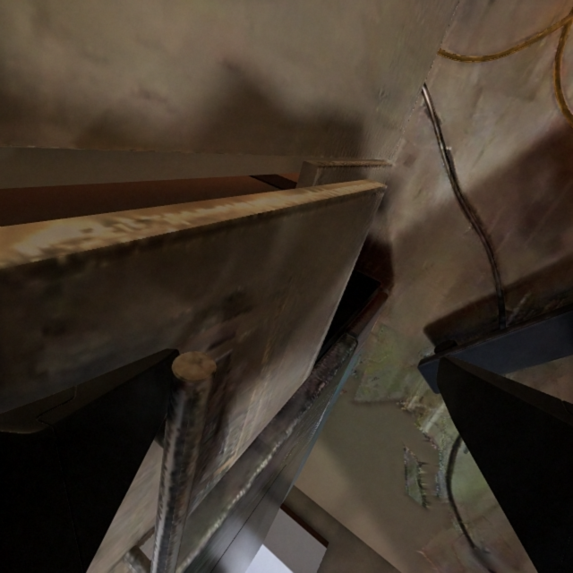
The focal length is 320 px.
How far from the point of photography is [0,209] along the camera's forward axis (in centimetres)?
14.5

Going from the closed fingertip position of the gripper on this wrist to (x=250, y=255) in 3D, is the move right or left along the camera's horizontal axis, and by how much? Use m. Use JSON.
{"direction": "left", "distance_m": 0.023}

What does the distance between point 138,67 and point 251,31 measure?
0.248 ft

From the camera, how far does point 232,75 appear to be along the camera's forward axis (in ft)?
0.592

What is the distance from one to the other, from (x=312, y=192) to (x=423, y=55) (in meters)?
0.391

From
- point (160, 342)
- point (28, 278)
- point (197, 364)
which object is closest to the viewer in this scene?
point (28, 278)

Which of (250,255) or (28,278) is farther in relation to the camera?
(250,255)

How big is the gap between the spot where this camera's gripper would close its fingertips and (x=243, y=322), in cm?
6.1

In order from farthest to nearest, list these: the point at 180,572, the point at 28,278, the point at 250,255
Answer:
1. the point at 180,572
2. the point at 250,255
3. the point at 28,278

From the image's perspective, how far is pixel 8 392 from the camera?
0.240ft

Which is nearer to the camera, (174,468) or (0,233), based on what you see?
(0,233)

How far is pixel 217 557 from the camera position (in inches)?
12.73

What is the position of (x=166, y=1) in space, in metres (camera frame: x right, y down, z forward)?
(-0.050, -0.119, 0.134)

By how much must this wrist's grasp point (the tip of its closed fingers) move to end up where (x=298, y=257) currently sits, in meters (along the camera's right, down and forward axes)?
(0.000, -0.045, 0.075)

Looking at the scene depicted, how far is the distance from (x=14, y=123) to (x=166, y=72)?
68mm

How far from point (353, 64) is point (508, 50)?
0.408 m

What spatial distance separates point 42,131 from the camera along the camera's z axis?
12.0 centimetres

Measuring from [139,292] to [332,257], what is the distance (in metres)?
0.171

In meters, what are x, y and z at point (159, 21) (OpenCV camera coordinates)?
(-0.054, -0.113, 0.135)

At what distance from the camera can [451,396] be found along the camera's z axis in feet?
0.323

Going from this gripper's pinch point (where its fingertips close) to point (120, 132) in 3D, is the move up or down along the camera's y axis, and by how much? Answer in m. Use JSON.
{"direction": "up", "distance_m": 0.097}

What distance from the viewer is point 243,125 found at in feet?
0.678

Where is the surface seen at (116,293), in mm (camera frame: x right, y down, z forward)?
(-46, 2, 86)

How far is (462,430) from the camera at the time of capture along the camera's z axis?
9.3cm

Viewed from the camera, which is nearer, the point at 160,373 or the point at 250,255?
the point at 160,373

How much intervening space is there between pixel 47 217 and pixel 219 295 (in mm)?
94

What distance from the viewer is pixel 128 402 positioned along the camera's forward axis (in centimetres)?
7.9
